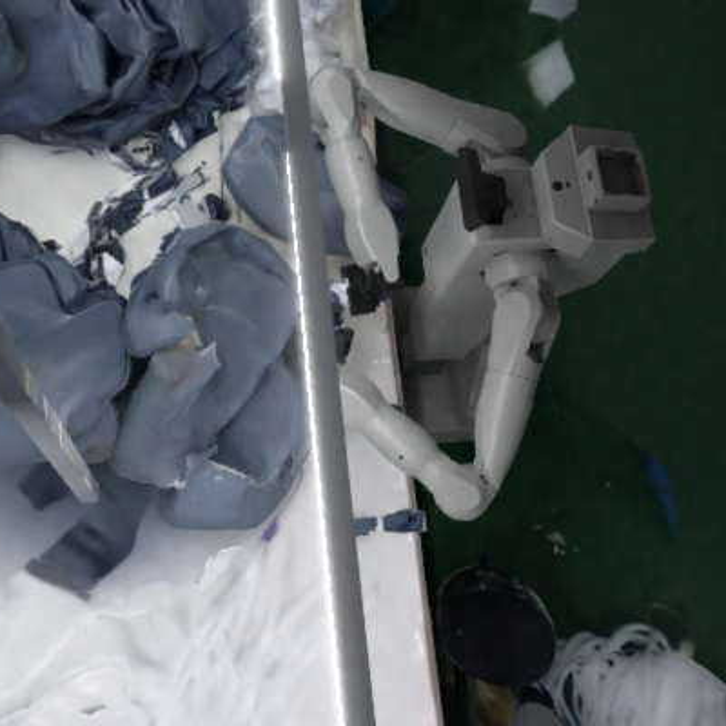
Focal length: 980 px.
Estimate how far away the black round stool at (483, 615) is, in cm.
262.3
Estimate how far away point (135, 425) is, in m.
2.306
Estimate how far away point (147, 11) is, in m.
2.719
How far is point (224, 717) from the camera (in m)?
2.362
